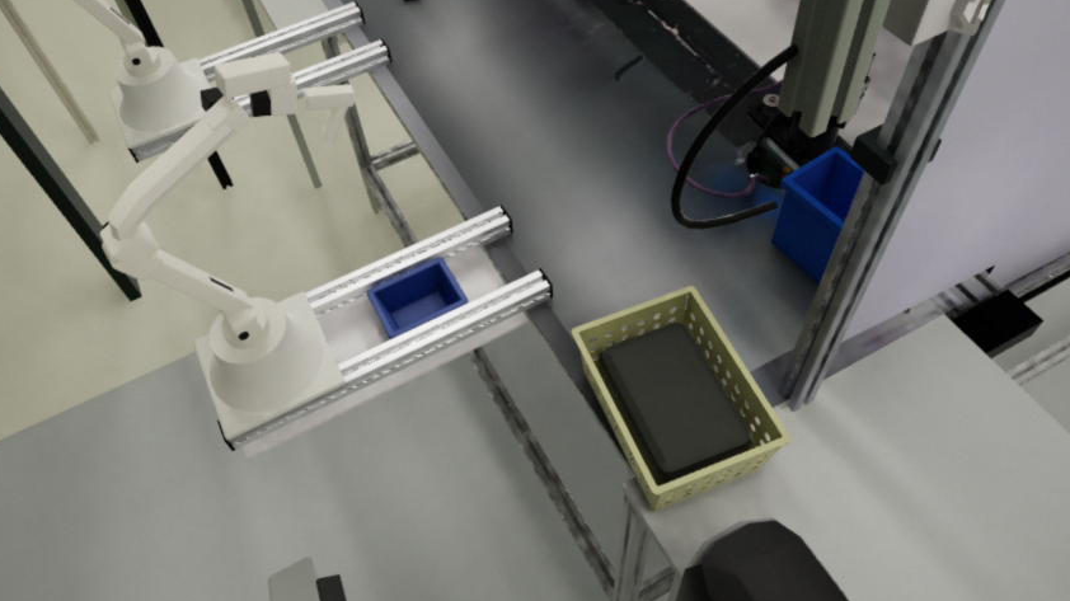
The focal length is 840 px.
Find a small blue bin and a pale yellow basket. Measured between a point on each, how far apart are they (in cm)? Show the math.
Small blue bin: pixel (411, 299), depth ≈ 111.3 cm
Pale yellow basket: pixel (690, 435), depth ≈ 87.8 cm
Difference across the image ≈ 34.2 cm
Depth difference = 111.3 - 87.8 = 23.5 cm
Straight-line distance = √(difference across the image² + depth difference²) = √(34.2² + 23.5²) = 41.5 cm
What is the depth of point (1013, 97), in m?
0.715
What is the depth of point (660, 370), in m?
0.927
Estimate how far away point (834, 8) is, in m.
0.396
